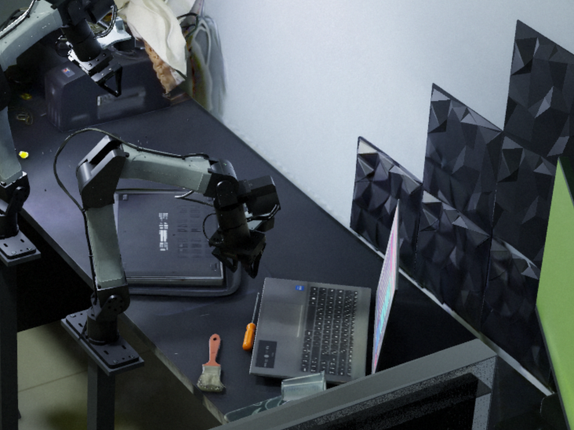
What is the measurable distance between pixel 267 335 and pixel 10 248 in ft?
2.09

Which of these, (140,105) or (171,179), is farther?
(140,105)

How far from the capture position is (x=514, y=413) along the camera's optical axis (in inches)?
155.98

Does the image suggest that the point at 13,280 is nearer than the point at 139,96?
Yes

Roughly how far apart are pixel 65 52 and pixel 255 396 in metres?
1.28

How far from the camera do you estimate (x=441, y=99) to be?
4217 millimetres

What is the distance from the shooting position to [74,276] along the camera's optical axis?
5.48 metres

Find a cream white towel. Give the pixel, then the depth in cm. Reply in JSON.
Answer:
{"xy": [163, 35], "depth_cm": 489.2}

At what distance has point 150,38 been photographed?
4887 mm

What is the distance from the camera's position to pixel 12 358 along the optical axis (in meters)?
4.56

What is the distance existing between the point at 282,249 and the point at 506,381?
25.52 inches

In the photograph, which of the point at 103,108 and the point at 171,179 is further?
the point at 103,108

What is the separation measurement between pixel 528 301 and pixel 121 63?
1265mm

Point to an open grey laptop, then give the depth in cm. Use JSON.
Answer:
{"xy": [292, 349], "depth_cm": 405.8}

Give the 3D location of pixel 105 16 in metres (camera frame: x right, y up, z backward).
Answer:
(-0.458, 0.501, -5.053)

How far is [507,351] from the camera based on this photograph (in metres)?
4.24

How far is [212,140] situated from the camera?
484.3 centimetres

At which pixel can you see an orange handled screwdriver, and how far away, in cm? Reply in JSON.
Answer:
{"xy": [250, 332], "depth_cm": 411.8}

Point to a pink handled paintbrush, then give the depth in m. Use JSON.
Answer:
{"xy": [205, 382], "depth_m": 3.963}

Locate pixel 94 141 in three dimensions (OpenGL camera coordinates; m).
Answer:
(-0.462, 0.177, -4.807)

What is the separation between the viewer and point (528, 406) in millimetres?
3982
